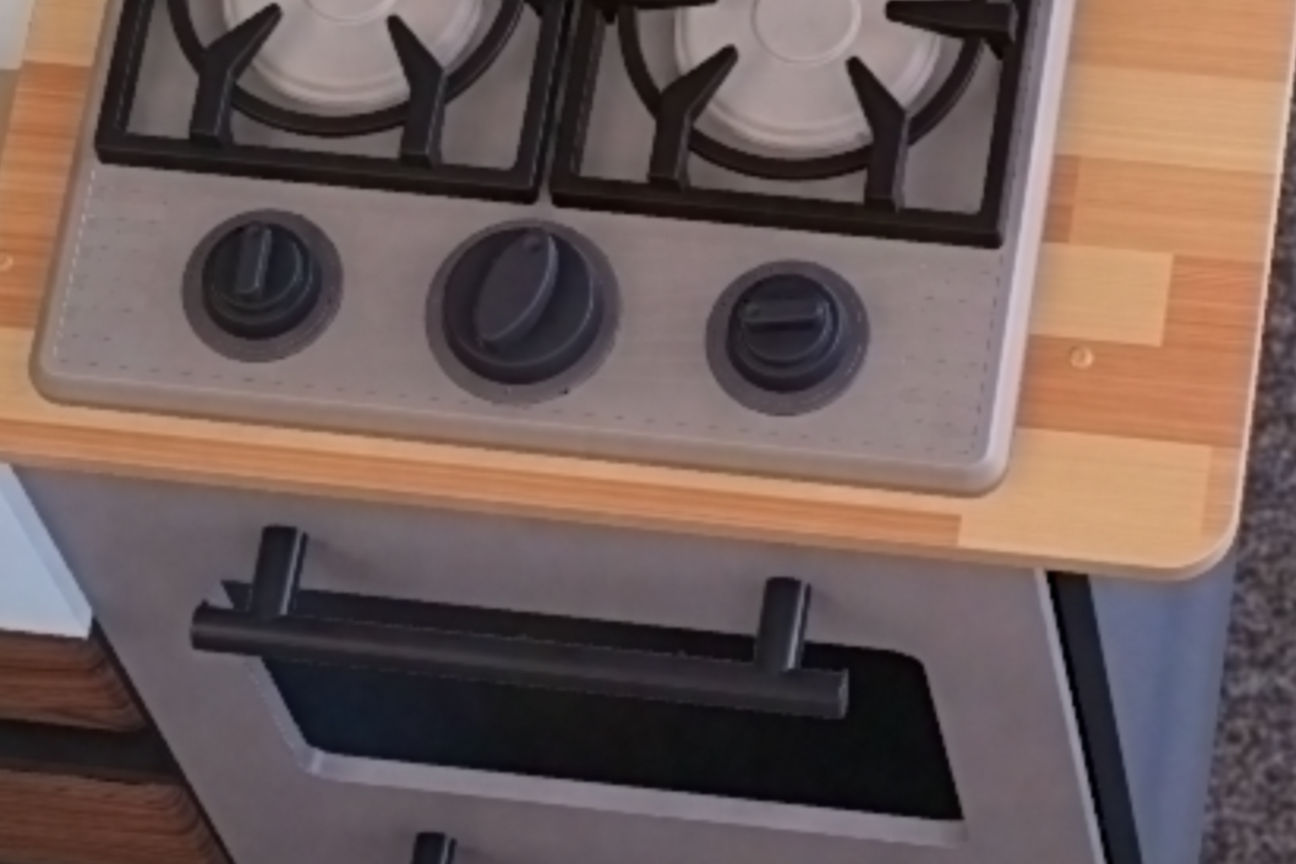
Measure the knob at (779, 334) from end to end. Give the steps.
Physical size ≈ 3.6 cm
Opposite edges: (726, 334), (847, 334)
Size in pixels = 847 − 726 = 121 px
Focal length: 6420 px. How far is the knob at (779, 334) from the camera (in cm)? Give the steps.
Distance from the camera = focal length × physical size ÷ size in pixels = 6420 × 3.6 ÷ 121 = 191.0 cm
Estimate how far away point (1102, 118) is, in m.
1.92
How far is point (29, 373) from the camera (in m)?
1.92
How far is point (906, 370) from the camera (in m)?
1.88
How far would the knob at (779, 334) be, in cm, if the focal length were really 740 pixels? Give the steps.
Distance from the camera = focal length × physical size ÷ size in pixels = 740 × 3.6 ÷ 121 = 22.0 cm
